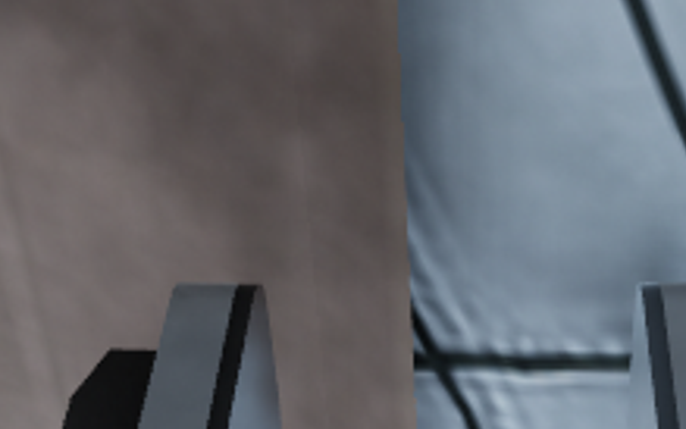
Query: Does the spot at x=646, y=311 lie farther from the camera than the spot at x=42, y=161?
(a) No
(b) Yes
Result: (a)
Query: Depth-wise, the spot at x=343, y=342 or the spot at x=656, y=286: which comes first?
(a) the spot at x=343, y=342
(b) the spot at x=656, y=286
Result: (b)
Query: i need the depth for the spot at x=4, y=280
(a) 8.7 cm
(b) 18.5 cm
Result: (b)
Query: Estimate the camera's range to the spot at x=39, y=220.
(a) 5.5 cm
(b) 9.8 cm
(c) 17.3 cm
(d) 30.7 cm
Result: (c)
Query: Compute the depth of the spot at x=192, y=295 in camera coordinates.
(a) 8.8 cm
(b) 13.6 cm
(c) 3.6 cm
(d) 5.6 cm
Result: (b)
